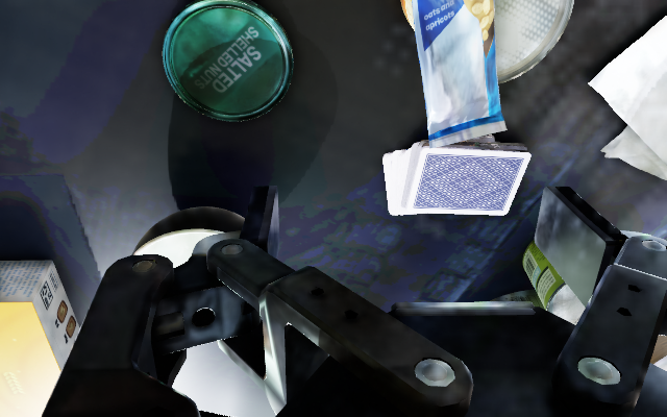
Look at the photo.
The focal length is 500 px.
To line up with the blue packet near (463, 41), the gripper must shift right.
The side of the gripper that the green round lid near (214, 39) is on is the left.
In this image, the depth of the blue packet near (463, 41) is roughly twenty-seven centimetres.
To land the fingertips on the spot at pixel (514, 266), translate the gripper sixteen centimetres right, twenty centimetres down and twenty-six centimetres forward.
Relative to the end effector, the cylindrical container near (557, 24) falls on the right.
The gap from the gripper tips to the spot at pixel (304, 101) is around twenty-one centimetres.
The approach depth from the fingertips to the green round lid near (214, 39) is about nineteen centimetres.
